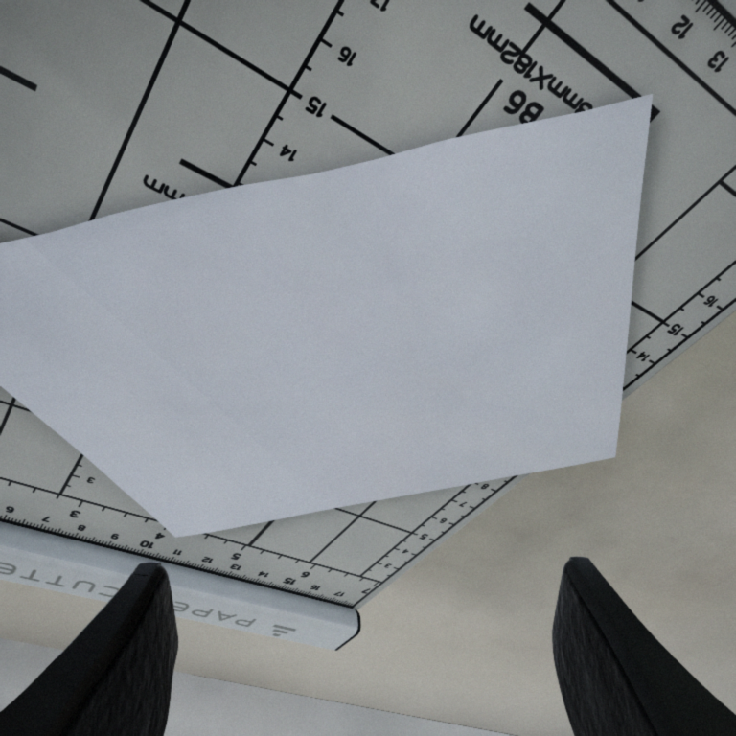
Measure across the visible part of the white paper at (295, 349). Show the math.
Actual size ≈ 14.1 cm
Edges: (28, 409), (633, 275)
Size in pixels = √((633 − 28)² + (409 − 275)²) = 620 px
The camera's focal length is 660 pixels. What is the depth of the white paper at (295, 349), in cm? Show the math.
Distance = focal length × actual size / size in pixels = 660 × 14.1 / 620 = 15.0 cm
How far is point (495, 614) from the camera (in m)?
0.329
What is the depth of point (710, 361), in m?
0.217
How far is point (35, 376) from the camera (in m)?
0.147
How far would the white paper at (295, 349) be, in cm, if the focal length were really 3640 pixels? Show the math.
Distance = focal length × actual size / size in pixels = 3640 × 14.1 / 620 = 82.8 cm
